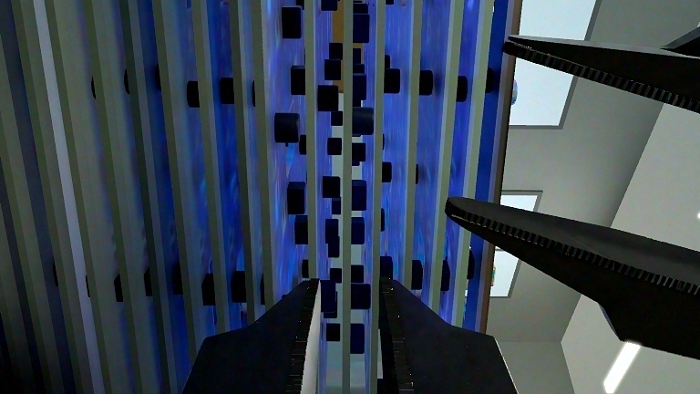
I want to know how far the spot at pixel (272,90) is from the camera. [inches] Roughly is fine.
4 inches
Say whether the blue panel at pixel (361,297) is located less than 2 inches from the camera that shot this. Yes or no?
no
Estimate the true distance between the blue panel at pixel (361,297) and the spot at pixel (272,90). [inches] Roughly is fine.
2 inches
